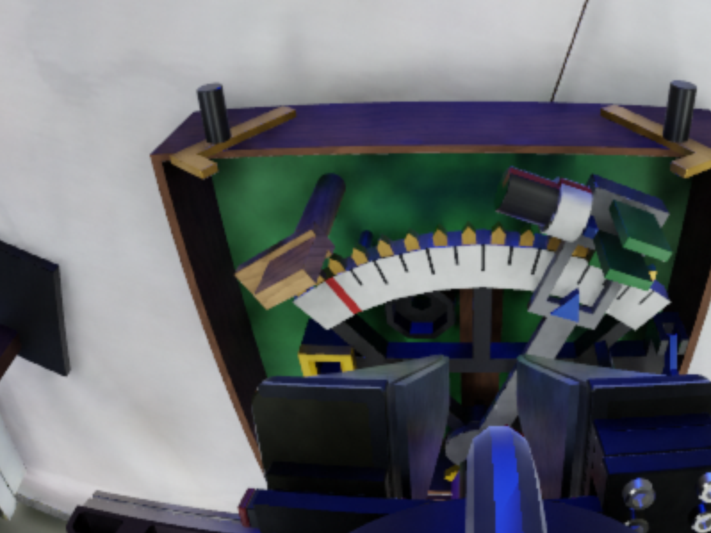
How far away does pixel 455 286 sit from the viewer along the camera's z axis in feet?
0.686

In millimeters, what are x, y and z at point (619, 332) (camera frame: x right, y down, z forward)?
(101, 26, 210)

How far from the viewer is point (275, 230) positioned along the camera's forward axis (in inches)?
10.13

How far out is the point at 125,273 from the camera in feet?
0.977

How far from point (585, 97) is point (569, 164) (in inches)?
1.09

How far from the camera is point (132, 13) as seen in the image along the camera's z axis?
0.214m

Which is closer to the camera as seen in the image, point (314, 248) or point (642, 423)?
point (642, 423)

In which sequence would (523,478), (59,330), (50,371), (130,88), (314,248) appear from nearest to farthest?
1. (523,478)
2. (314,248)
3. (130,88)
4. (59,330)
5. (50,371)

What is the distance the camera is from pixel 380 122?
20.2cm

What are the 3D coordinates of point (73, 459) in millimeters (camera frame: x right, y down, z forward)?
(-236, 155, 433)

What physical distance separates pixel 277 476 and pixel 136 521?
3.2cm

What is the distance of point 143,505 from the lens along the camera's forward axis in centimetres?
11.5

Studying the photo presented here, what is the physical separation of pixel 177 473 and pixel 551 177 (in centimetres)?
34.2

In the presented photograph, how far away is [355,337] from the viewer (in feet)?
0.761

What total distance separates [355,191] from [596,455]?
16.3cm

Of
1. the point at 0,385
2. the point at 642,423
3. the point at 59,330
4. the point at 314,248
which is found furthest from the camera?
the point at 0,385

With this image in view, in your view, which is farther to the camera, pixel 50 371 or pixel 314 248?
pixel 50 371

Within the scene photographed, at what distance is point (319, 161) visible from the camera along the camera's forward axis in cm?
23.3

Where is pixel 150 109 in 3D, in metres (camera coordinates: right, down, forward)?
(-0.090, -0.066, 0.239)

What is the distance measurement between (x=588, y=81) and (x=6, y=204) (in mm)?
295

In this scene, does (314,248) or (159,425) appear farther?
(159,425)

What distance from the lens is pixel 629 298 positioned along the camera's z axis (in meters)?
0.200
